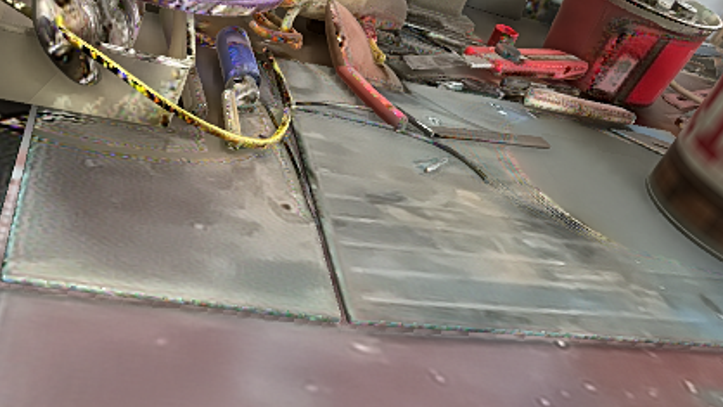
Between the grey flat board at (606, 264) and pixel (460, 49), the one lying at greater depth is pixel (460, 49).
Straight-line distance, the grey flat board at (606, 264) to pixel (268, 33): 25.9 centimeters.
The picture puts pixel (623, 61) at a depth of 68.5 centimeters.
Measured from the camera, pixel (364, 158) is 45.9 centimeters away.
Pixel (61, 208) appears at a camera distance of 32.4 centimeters.
The depth at pixel (268, 33) is 47.9 centimeters.
